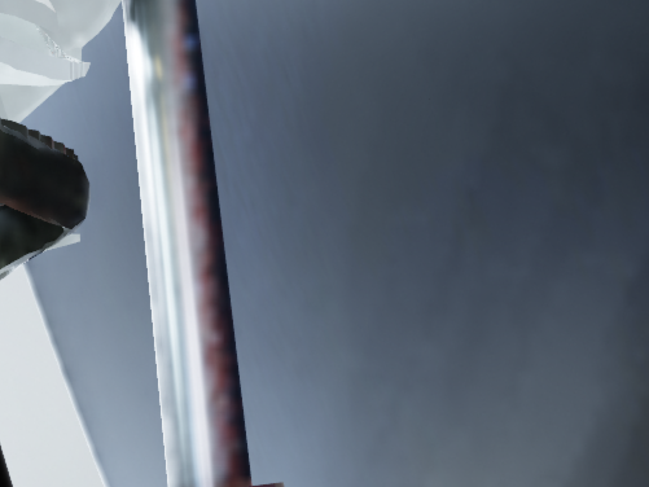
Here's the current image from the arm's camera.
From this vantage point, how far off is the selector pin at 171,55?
9.8 cm

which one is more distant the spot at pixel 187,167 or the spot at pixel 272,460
the spot at pixel 272,460

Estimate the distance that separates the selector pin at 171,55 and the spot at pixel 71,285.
27.5 cm

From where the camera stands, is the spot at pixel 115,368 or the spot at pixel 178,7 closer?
the spot at pixel 178,7

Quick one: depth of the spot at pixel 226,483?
8.8 cm

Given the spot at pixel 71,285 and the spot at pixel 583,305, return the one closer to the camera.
the spot at pixel 583,305

